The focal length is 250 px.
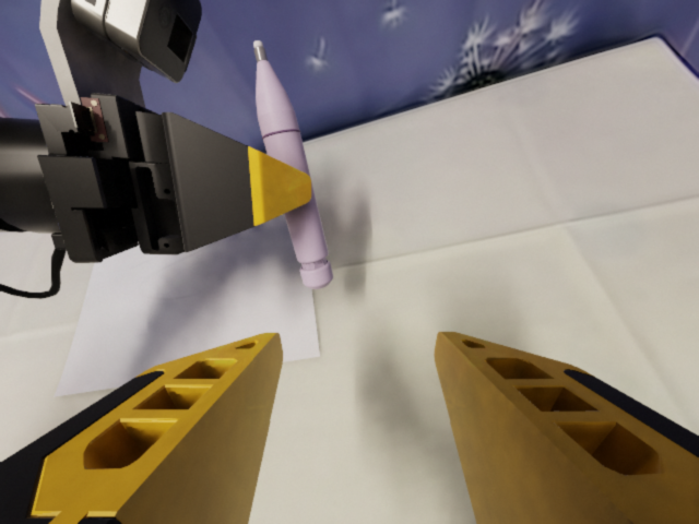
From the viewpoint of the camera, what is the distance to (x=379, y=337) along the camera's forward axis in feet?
0.72

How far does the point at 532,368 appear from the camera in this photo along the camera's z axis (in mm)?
65

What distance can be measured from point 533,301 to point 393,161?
0.637ft

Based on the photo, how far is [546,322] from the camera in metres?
0.20

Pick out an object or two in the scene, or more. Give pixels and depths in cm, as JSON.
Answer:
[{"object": "light purple tapered cylinder", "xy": [283, 112], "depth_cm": 13.5}]

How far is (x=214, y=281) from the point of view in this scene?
277 mm

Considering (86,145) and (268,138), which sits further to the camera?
(268,138)

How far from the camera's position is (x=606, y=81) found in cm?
26.2

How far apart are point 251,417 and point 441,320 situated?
0.18m

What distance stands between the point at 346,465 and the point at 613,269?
255 millimetres

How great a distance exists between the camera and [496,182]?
0.25 meters

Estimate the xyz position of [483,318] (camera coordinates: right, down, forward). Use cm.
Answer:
(10.9, 4.6, 20.6)

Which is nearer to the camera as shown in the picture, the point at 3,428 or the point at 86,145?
the point at 86,145

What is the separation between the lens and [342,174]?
11.65 inches

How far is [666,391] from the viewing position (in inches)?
6.51

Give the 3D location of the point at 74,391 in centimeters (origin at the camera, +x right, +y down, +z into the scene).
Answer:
(-28.4, 13.4, 26.2)

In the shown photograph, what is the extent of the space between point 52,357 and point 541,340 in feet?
1.64

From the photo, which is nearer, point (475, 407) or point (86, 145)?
point (475, 407)
